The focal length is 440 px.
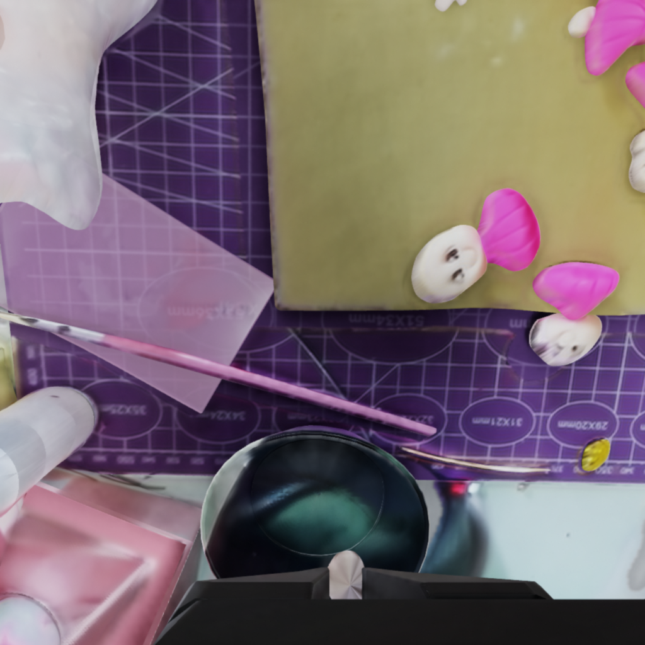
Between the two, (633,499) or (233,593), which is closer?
(233,593)

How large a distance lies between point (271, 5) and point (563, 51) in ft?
0.32

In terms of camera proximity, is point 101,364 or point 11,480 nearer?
point 11,480

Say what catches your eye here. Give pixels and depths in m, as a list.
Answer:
- pink dress doll (437, 281): 0.158 m
- pink paintbrush (160, 356): 0.169 m

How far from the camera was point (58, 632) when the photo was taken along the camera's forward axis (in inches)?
7.75

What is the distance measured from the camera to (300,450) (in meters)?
0.18

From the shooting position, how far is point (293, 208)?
0.16 metres

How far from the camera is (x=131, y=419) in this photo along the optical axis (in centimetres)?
18.3

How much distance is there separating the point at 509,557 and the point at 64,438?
0.19 meters

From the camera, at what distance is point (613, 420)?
0.607 feet

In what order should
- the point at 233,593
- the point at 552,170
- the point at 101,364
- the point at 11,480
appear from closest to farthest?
the point at 233,593 < the point at 11,480 < the point at 552,170 < the point at 101,364

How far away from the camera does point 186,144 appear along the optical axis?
6.45 inches

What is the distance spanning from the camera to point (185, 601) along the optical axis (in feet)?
0.20

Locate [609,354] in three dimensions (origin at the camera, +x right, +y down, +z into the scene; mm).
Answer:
(116, 13, 180)

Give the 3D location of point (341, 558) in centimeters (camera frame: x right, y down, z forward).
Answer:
(0.6, 6.8, 12.8)

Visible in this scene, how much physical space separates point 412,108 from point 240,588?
148mm

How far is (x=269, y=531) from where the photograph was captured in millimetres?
182

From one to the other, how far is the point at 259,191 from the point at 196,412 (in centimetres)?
9.3
